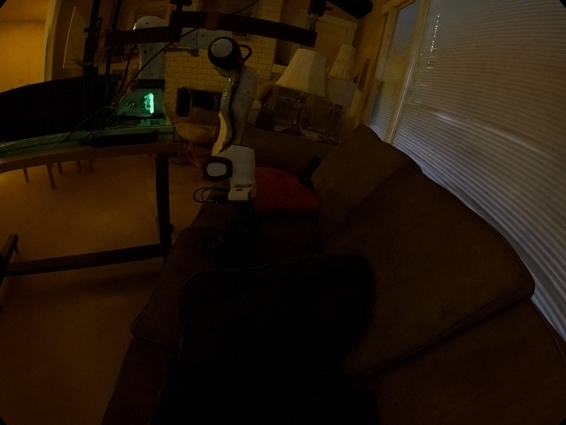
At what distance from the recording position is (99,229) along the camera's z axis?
50.42 inches

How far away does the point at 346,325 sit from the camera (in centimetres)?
44.9

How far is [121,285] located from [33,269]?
0.553 metres

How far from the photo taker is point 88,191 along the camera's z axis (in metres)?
1.587

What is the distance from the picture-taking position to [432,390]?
27.0 centimetres

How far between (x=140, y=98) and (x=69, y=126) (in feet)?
0.948

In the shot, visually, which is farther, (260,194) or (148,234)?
(148,234)

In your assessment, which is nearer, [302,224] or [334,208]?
[334,208]

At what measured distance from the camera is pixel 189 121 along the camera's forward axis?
2.242 m

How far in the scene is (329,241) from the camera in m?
0.858

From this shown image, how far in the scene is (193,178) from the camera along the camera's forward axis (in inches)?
84.50

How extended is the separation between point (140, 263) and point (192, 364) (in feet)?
3.294

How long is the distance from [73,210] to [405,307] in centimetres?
207.8

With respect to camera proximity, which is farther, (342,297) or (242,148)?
(242,148)

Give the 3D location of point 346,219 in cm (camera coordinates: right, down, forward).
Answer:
(22.1, 2.6, 81.3)

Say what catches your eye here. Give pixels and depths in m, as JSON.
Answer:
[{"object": "table lamp", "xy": [315, 77], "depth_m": 1.708}, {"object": "cushion", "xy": [396, 229], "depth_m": 0.551}, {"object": "tape roll", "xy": [202, 249], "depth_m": 0.753}]

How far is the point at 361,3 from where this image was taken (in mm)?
286

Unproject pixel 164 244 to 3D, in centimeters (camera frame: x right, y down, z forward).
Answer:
(-61.6, 16.6, 114.4)
